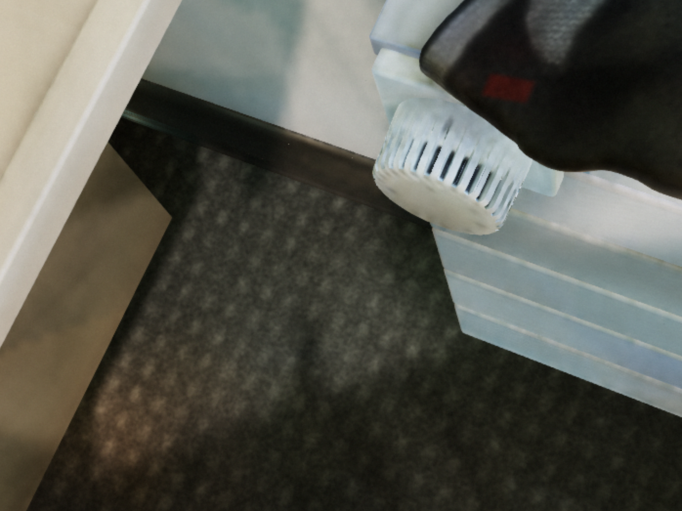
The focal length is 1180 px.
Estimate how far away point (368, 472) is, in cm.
104.7
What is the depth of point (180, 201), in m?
1.167
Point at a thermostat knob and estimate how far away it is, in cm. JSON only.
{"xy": [465, 191], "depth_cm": 47.4}
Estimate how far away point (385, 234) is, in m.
1.115
